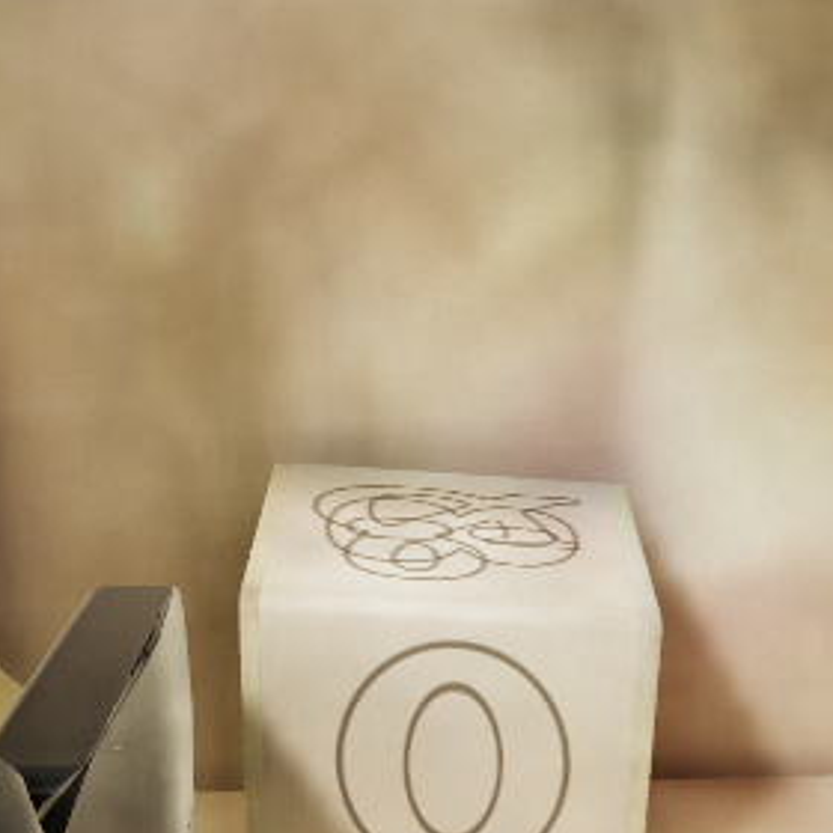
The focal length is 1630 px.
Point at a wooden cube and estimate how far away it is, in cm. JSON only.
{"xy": [385, 810], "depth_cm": 12.1}
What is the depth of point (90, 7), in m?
0.12
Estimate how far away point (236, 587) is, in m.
0.14
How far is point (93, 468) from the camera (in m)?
0.14
